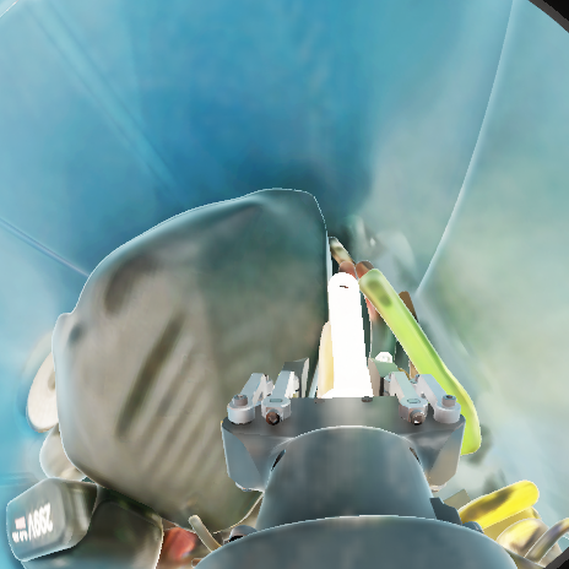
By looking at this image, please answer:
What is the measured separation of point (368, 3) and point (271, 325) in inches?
8.73

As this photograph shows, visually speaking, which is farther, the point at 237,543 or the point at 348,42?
the point at 348,42

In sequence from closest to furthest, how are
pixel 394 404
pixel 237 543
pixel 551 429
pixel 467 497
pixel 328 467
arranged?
pixel 237 543 < pixel 328 467 < pixel 394 404 < pixel 551 429 < pixel 467 497

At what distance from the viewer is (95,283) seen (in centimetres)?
18.2

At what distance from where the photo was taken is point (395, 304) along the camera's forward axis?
0.277 m

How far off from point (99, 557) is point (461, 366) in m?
0.340

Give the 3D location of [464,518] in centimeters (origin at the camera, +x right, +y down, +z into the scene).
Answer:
(11.1, 14.3, 15.4)

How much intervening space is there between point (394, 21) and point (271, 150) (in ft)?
0.497

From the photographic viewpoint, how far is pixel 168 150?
0.753ft

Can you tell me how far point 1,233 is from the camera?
20.0 centimetres

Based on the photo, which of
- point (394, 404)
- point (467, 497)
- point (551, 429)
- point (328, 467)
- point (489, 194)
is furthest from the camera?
point (467, 497)

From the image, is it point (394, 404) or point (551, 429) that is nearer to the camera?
point (394, 404)

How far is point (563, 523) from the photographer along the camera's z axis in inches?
4.15

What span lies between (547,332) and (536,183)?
87 millimetres

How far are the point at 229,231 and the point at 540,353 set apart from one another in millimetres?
210

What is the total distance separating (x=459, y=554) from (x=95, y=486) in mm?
259

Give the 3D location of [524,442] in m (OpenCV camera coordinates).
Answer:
(0.200, 0.128, 0.212)

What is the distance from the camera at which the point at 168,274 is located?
7.44 inches

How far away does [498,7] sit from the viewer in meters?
0.082

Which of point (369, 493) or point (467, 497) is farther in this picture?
point (467, 497)

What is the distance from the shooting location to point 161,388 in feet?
0.669

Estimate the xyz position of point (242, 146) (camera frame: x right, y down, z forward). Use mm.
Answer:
(-34, -110, 255)

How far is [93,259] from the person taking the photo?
26.7 centimetres
